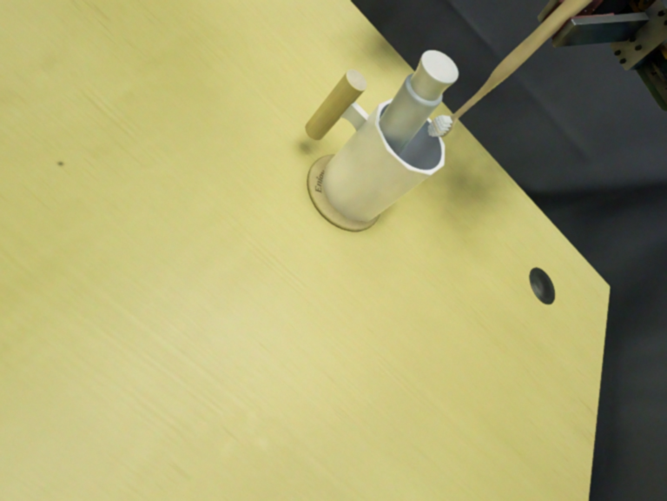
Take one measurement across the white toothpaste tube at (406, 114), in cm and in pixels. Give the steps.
Real span: about 3.4 cm
Edge pixels: (390, 102), (421, 126)
Span in the image = sqrt((421 - 390)^2 + (126 - 102)^2) = 39 px
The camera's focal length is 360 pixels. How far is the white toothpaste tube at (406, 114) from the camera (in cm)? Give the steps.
Distance from the camera = focal length * real span / span in the image = 360 * 3.4 / 39 = 31.4 cm
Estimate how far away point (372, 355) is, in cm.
36.3
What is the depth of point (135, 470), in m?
0.243
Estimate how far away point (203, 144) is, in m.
0.355
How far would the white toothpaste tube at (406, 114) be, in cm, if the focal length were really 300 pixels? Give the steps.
Distance from the camera = focal length * real span / span in the image = 300 * 3.4 / 39 = 26.2 cm
